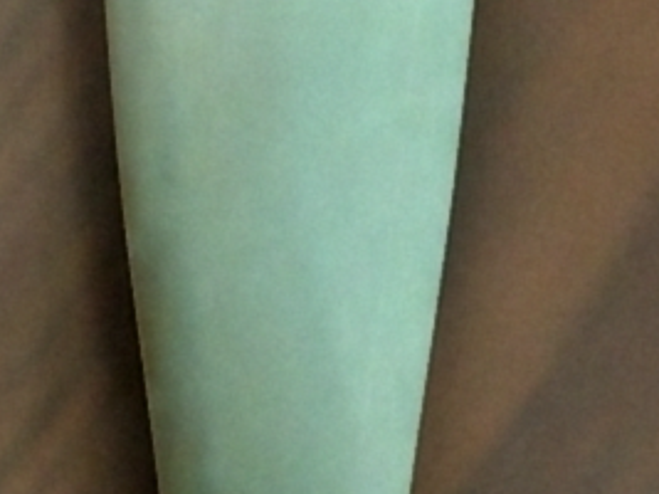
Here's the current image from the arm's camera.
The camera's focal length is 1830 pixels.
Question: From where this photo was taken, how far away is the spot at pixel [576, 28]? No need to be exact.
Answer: 5 in

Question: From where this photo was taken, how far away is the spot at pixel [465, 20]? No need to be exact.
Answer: 4 in

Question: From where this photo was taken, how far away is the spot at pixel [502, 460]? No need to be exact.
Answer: 5 in

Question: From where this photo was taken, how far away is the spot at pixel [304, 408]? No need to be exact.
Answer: 4 in

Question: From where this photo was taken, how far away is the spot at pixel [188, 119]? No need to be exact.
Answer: 4 in

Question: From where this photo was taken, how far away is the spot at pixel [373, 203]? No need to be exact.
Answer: 4 in

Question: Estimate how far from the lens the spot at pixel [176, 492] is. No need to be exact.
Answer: 5 in

